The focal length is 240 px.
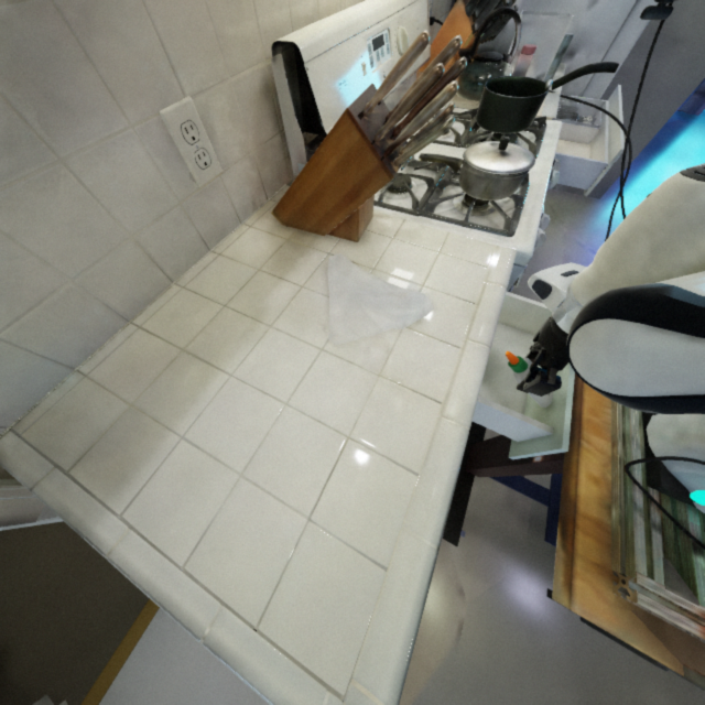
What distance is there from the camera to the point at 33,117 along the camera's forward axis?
0.28m

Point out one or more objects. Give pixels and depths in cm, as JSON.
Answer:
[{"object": "burner grate", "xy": [508, 223], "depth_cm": 55.8}, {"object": "black pot", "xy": [497, 108], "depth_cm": 71.7}]

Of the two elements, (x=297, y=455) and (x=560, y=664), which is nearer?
(x=297, y=455)

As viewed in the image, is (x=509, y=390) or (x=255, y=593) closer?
(x=255, y=593)

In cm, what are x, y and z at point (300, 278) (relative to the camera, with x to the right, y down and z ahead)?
(-11.0, -15.7, 50.4)

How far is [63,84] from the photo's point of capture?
0.944ft

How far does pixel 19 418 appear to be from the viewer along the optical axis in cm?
36.9

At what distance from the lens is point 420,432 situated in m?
0.35

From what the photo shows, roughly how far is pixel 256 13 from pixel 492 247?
2.096 feet

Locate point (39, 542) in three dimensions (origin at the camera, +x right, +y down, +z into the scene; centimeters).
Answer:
(-135.6, 82.2, 103.2)

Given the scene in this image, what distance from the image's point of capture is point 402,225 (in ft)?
1.91

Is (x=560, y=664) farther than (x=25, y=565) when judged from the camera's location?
No

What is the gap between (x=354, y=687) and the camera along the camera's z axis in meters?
0.24

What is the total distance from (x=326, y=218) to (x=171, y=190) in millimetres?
285

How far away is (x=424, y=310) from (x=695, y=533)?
1.720ft

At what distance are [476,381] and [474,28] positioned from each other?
4.375 feet

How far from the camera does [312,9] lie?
0.54 meters

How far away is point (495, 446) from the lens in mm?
814
